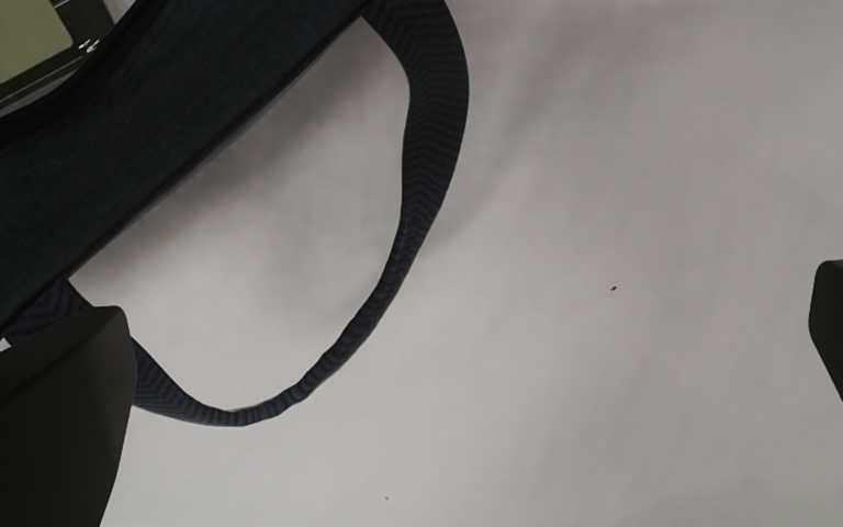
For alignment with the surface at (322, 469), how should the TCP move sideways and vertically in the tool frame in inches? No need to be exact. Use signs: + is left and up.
1, -7
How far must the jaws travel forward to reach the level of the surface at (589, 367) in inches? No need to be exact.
9
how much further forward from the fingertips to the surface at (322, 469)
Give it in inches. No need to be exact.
8
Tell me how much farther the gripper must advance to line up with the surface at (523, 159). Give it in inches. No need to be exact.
10
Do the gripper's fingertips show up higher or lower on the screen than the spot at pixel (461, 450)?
higher
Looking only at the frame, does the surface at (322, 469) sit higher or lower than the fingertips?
lower
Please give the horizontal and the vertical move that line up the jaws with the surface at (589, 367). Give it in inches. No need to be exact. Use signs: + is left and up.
-3, -6
